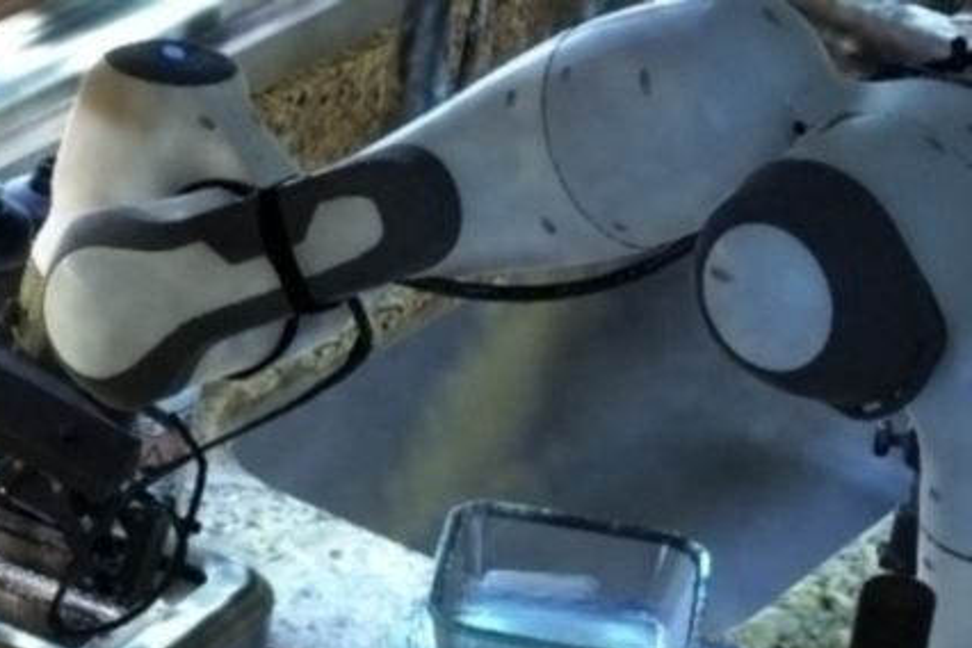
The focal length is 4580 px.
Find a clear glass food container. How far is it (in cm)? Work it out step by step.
Pixel: (637, 633)
Edges: (429, 593), (699, 638)
Apparent size = √((699 − 429)² + (638 − 593)²) = 274 px
True size ≈ 16.3 cm
Distance from the camera = focal length × true size / apparent size = 4580 × 16.3 / 274 = 272.5 cm
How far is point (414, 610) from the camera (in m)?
2.862
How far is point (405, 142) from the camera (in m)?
2.143
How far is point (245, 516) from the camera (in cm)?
294.1
